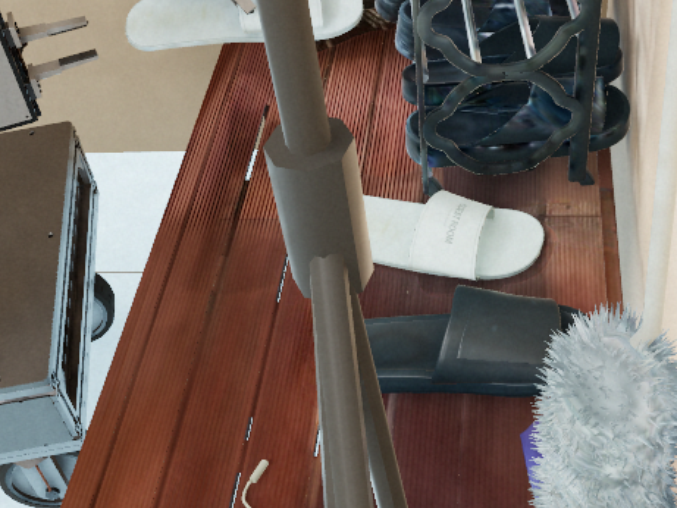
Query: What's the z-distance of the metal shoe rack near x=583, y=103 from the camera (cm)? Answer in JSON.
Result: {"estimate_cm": 117}
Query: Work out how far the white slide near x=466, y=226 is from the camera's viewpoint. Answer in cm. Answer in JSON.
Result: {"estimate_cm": 117}
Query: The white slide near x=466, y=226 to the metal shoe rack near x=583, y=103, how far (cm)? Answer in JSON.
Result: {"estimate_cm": 19}
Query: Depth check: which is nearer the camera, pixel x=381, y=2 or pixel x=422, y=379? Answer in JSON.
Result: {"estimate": "pixel x=422, y=379"}
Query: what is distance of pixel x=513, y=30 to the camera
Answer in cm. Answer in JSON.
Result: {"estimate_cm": 133}
